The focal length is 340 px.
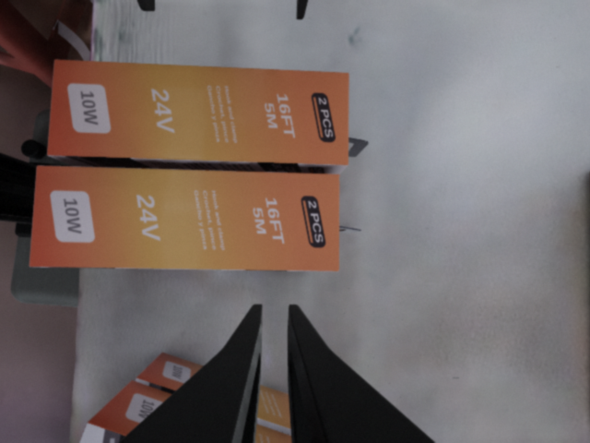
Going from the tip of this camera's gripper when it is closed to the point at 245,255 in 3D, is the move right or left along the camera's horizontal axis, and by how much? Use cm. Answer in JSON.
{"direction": "left", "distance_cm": 2.0}

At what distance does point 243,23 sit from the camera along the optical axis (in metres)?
0.298

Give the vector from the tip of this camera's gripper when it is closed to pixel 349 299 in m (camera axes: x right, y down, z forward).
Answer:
(0.053, 0.033, 0.171)

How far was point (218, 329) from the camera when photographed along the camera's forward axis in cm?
27.6

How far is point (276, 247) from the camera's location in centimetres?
18.2

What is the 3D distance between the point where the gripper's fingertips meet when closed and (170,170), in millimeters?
109

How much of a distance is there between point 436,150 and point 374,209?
7.8 centimetres

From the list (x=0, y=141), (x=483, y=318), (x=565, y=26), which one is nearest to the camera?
(x=483, y=318)

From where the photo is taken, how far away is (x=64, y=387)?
92.2 cm

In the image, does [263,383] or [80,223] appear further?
[263,383]

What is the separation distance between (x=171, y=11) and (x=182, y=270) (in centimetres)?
22.8

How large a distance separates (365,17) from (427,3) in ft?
0.197

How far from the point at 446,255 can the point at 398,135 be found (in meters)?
0.113

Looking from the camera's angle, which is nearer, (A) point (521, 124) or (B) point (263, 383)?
(B) point (263, 383)

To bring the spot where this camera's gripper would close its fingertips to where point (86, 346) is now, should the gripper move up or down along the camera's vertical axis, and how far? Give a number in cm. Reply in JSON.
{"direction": "down", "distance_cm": 6.8}

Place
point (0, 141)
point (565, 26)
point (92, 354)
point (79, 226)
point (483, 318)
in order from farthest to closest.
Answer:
1. point (0, 141)
2. point (565, 26)
3. point (483, 318)
4. point (92, 354)
5. point (79, 226)

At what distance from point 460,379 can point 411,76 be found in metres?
0.268

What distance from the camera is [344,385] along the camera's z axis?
0.065 m

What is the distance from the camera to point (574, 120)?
314mm

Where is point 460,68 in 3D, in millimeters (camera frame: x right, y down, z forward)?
(150, -139, 310)

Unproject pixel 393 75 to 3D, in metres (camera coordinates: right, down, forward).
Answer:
(0.088, -0.131, 0.304)

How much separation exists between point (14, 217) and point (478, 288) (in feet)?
2.160

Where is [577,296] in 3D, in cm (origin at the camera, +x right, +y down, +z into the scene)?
(24.7, 6.6, 30.2)

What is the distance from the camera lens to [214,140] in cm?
18.4

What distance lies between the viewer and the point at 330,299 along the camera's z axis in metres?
0.285

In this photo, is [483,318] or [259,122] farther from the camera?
[483,318]

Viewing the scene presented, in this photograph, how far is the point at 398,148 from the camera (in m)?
0.300
